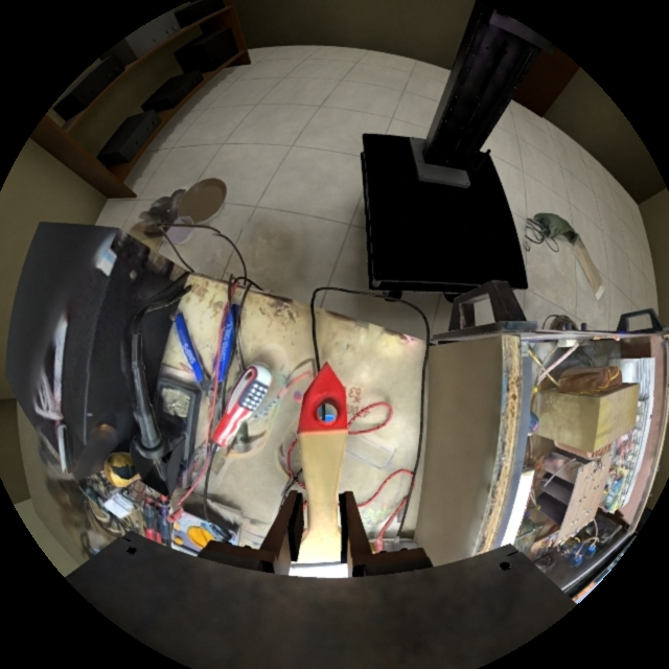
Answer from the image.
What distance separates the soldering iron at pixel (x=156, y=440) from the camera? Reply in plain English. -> 21.2 centimetres.
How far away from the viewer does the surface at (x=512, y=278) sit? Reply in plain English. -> Approximately 56.6 centimetres.
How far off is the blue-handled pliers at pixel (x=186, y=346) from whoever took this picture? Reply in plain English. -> It's roughly 26.9 centimetres from the lens.
